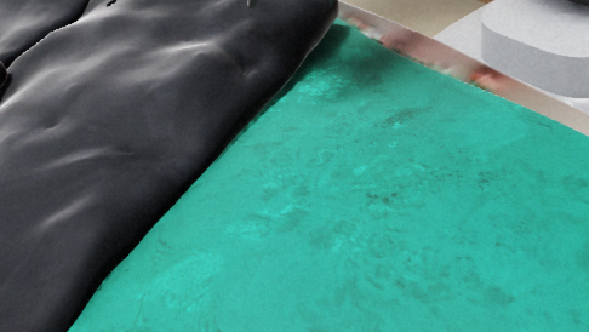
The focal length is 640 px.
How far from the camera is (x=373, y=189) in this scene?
0.423m

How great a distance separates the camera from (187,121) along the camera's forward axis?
0.502 m

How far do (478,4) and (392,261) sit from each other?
1.453 m

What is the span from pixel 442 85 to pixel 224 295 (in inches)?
9.88

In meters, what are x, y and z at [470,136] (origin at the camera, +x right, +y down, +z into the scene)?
(0.123, -0.021, 0.445)

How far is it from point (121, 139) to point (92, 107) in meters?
0.047

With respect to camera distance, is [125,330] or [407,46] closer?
[125,330]

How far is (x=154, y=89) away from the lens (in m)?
0.516

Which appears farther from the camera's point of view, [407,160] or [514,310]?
[407,160]

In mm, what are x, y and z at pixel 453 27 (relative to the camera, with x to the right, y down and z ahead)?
(277, -241, 1116)

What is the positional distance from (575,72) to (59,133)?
0.641m

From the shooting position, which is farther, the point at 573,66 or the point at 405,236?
the point at 573,66

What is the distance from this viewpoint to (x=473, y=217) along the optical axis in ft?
1.247

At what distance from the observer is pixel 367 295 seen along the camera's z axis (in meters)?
0.355

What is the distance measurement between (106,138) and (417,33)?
29.5 centimetres

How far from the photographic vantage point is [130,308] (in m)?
0.397

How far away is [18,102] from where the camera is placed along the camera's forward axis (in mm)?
556

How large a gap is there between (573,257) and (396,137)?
0.541ft

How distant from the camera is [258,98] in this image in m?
0.535

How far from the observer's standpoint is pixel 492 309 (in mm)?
324

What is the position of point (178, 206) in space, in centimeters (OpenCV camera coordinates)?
(-8.2, 2.9, 46.5)

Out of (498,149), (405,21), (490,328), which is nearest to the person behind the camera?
(490,328)

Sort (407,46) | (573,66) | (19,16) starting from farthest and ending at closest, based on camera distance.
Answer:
1. (573,66)
2. (19,16)
3. (407,46)
